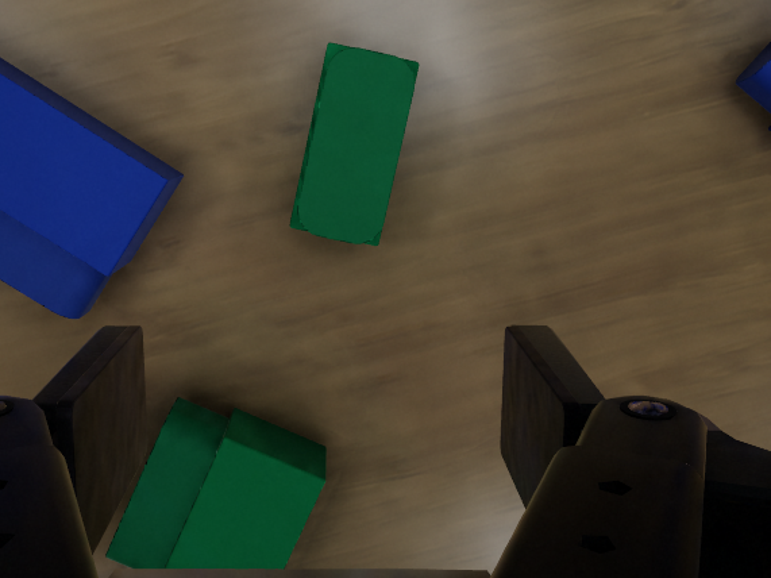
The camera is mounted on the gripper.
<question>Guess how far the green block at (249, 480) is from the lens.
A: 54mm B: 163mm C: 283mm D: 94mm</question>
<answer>C</answer>
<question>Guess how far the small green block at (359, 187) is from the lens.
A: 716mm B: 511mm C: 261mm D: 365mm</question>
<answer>C</answer>
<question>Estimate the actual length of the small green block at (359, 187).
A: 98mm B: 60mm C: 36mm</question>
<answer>B</answer>
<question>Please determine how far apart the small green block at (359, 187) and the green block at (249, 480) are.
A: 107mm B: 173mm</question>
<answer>A</answer>
